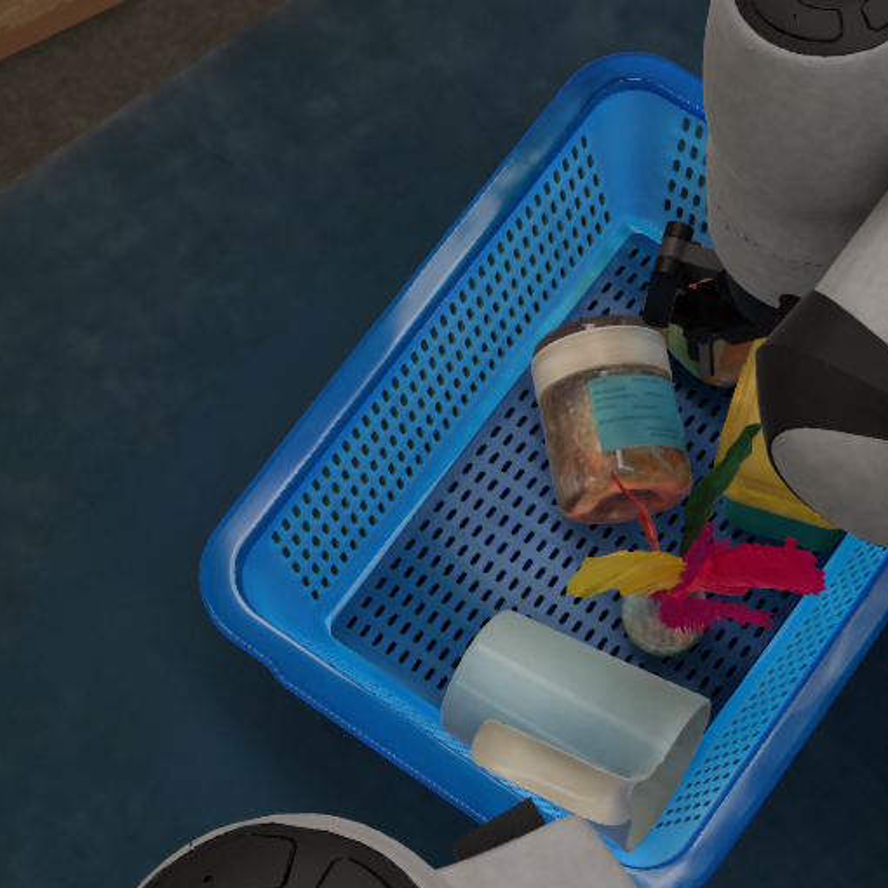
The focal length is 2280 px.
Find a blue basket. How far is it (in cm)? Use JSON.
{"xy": [326, 666], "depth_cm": 100.2}
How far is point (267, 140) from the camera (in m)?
1.208
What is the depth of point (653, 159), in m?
1.140
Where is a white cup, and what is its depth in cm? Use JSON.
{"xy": [629, 740], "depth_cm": 101.4}
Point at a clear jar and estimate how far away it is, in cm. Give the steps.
Pixel: (639, 423)
Edges: (548, 457), (682, 431)
Size in pixels = sqrt((682 - 548)^2 + (457 - 431)^2) = 136 px
Actual size: about 6.5 cm
Depth = focal length * actual size / size in pixels = 2280 * 6.5 / 136 = 109.0 cm
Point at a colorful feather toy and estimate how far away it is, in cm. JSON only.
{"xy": [659, 617], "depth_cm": 107.3}
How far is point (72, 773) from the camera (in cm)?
109.8
